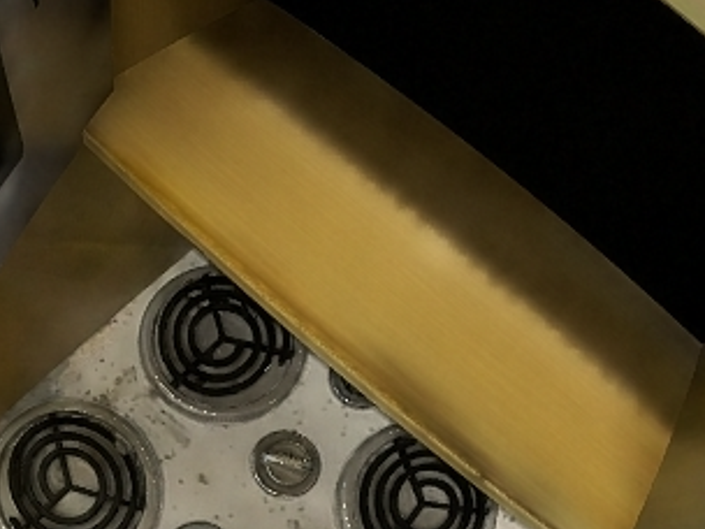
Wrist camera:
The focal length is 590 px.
Query: what is distance of the hob knob at pixel 284,455 to the camera
Result: 0.410m
Query: Find the depth of point 40,175.
Result: 0.209m
Query: i need the depth for point 627,168
Result: 0.237m
Query: In three-dimensional space, how far apart are the hob knob at pixel 284,455 and point 307,267?
Result: 0.230m
Query: point 202,295 further than 0.9m from cam
(Y/N)
Result: N
Query: Which object lies further away from the lens, point 483,221 or point 307,267?
Result: Point 483,221
